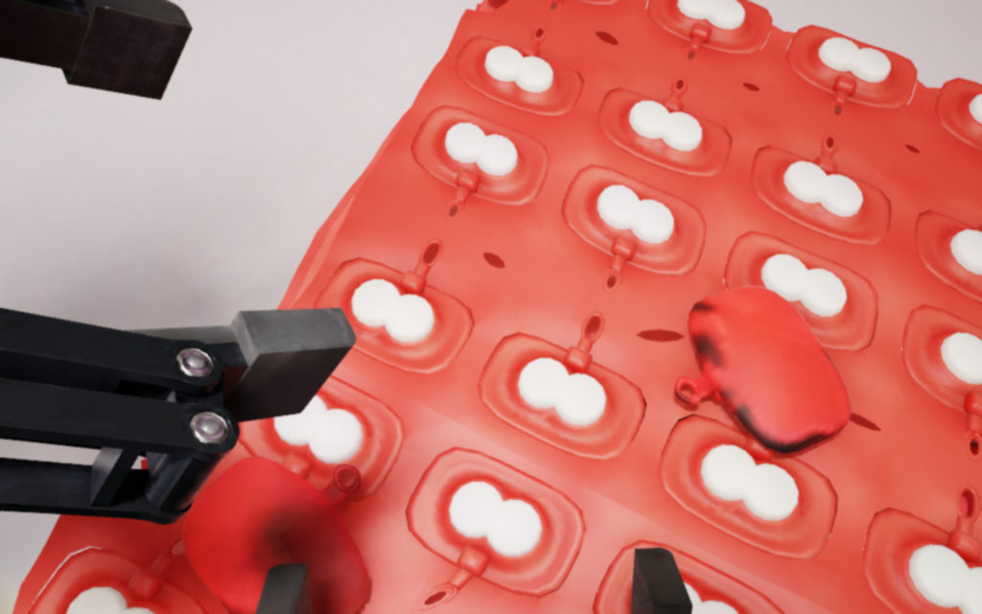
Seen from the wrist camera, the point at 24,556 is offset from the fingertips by 0.17 m left.
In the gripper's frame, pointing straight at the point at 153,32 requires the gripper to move up.
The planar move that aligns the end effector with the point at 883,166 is 0.15 m right and 0.06 m up.
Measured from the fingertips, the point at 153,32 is 0.13 m away.
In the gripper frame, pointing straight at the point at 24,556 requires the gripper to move down.
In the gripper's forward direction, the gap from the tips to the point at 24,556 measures 0.12 m.
